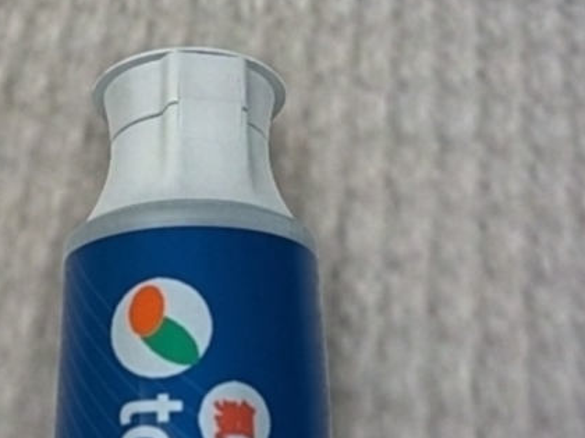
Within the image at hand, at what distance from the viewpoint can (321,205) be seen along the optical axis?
0.147 meters

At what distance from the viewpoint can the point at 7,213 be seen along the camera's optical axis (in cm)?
14.1

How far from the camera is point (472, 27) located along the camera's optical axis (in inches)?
6.45

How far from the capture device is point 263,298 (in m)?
0.105

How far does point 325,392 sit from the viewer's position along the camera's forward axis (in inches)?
4.36

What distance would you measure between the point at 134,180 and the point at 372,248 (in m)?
0.048

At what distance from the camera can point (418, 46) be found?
0.161 metres

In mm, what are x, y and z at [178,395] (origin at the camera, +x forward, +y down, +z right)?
(98, 20, -13)

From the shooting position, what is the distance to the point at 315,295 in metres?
0.115

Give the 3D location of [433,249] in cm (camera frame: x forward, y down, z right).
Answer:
(14.6, 0.5, 2.3)

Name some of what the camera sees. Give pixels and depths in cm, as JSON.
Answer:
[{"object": "toothpaste tube", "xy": [180, 363], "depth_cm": 9.9}]

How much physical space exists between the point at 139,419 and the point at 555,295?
0.077 meters

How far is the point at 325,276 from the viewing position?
0.143 m
